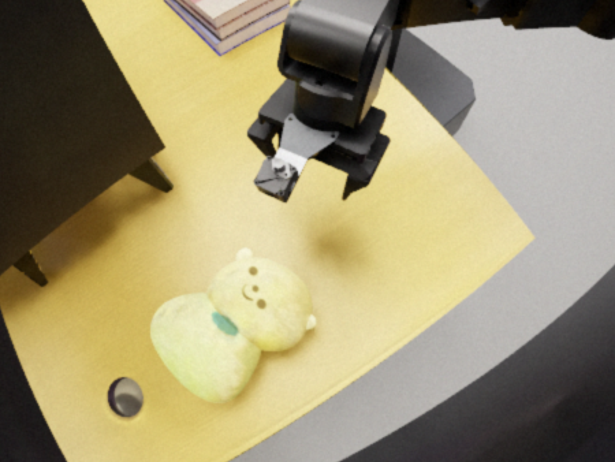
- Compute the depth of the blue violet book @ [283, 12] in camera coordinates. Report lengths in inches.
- 28.4 inches
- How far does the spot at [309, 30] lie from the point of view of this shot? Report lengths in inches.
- 10.6 inches
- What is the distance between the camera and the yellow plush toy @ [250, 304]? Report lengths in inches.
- 18.4 inches
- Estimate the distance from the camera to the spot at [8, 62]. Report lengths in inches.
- 10.4 inches
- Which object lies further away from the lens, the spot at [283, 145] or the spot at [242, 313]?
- the spot at [242, 313]
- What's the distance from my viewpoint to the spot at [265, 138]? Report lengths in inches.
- 14.8 inches
